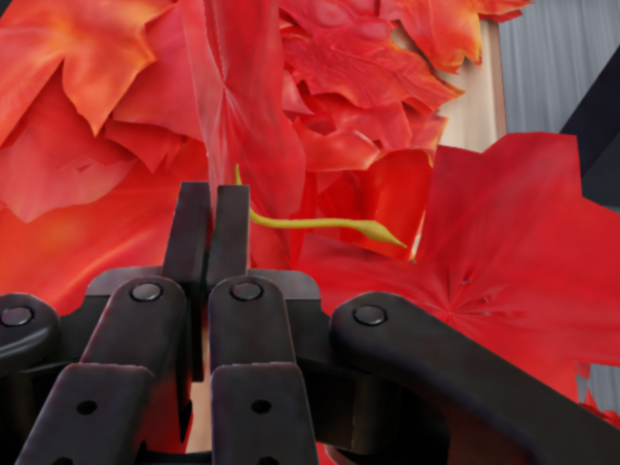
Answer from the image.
How far do the fingertips need to slide left or right to match up with the red maple leaf @ (367, 69)? Answer in cm. Roughly is fine. Tell me briefly. I'd say 6 cm right.
Is the separation between the maple leaf @ (423, 7) and the tool tip below 87 cm? yes
Determine if the end effector, advanced 59 cm along its pointing direction, would still be short of the red maple leaf @ (367, 69). no
